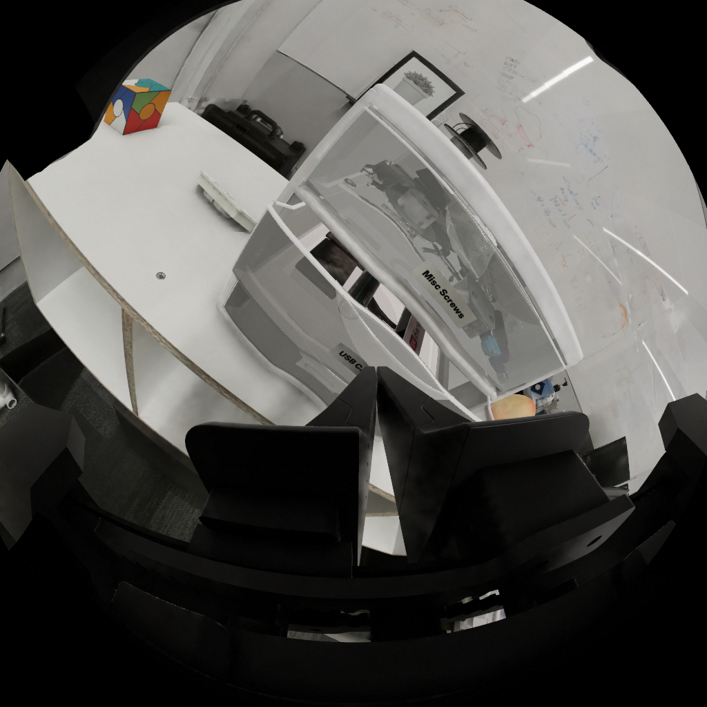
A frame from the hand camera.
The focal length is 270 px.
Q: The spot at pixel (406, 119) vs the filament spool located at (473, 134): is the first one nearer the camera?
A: yes
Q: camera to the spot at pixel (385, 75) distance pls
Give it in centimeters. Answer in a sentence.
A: Seen from the camera, the spot at pixel (385, 75) lies at a depth of 64.6 centimeters.
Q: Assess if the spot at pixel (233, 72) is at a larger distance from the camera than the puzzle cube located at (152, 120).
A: yes
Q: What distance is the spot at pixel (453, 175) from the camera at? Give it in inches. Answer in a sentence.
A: The spot at pixel (453, 175) lies at roughly 3.2 inches from the camera.
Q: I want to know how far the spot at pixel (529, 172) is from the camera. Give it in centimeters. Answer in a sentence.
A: The distance from the camera to the spot at pixel (529, 172) is 75.4 centimeters.
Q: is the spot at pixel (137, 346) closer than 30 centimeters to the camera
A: yes
